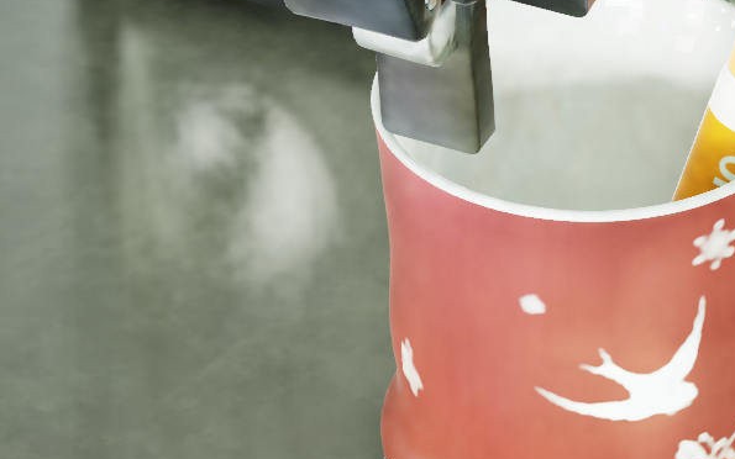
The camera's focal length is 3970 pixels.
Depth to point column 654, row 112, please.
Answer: ~87.3 centimetres
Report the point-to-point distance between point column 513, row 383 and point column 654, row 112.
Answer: ~8.4 centimetres
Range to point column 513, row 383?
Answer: ~82.2 centimetres
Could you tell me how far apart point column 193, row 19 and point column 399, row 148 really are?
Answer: ~22.7 centimetres
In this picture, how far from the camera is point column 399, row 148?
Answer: ~81.1 centimetres
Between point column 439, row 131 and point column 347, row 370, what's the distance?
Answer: ~16.0 centimetres
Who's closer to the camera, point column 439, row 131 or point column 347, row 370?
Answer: Point column 439, row 131
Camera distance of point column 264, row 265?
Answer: ~93.9 centimetres
